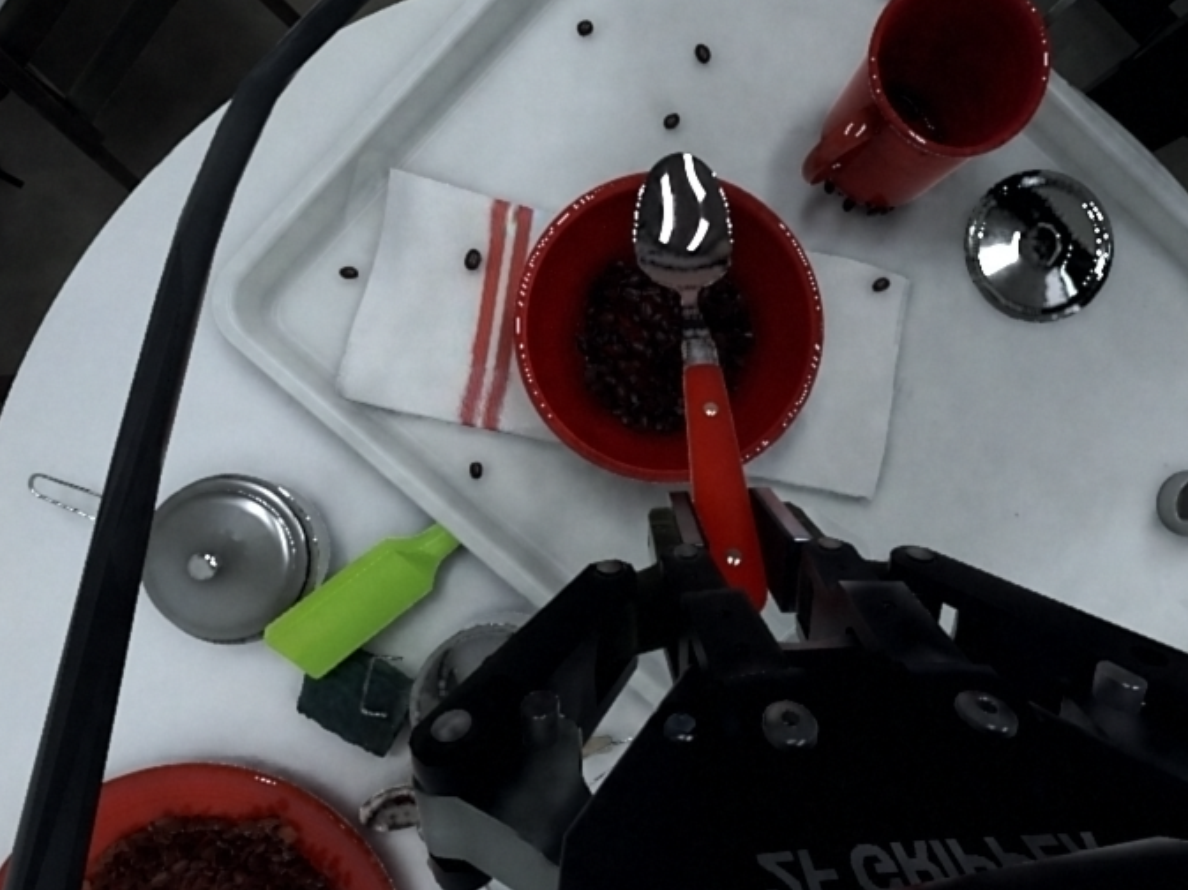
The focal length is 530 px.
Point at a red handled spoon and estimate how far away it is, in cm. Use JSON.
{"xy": [694, 258], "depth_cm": 22.8}
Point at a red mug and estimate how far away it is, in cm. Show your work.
Position in the image: (998, 75)
Edges: (863, 58), (1013, 138)
Apparent span = √((1013 − 863)² + (138 − 58)²) = 170 px
True span ≈ 8.4 cm
Distance from the camera = focal length × true span ÷ apparent span = 530 × 8.4 ÷ 170 = 26.2 cm
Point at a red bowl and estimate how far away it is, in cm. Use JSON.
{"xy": [549, 285], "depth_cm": 29.6}
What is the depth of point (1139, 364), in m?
0.349
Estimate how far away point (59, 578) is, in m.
0.336
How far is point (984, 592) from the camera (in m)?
0.106
